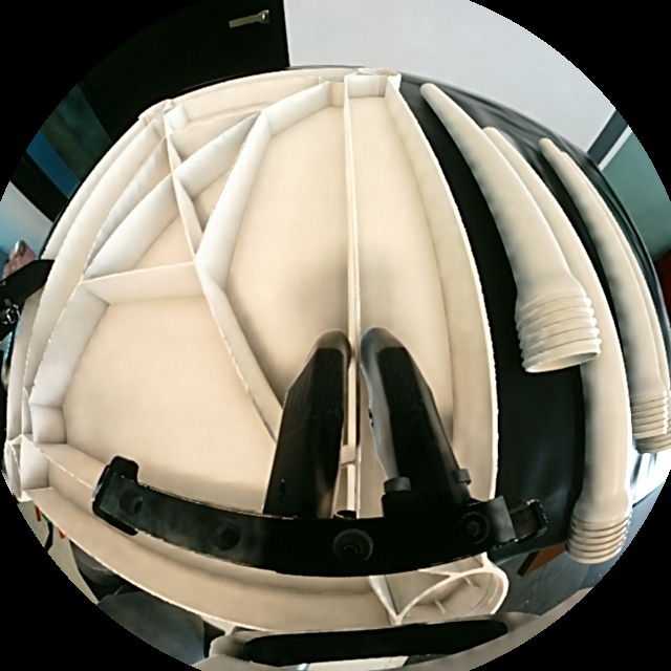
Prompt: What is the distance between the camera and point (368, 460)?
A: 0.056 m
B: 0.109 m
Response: B: 0.109 m

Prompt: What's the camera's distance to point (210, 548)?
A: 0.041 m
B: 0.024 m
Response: B: 0.024 m

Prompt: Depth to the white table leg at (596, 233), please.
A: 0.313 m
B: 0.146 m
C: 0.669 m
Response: B: 0.146 m

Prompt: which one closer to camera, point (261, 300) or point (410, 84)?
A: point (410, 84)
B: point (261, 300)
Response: B: point (261, 300)

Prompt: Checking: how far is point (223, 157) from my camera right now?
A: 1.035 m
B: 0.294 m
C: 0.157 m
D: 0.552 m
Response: C: 0.157 m

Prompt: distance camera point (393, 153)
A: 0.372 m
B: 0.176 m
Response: B: 0.176 m

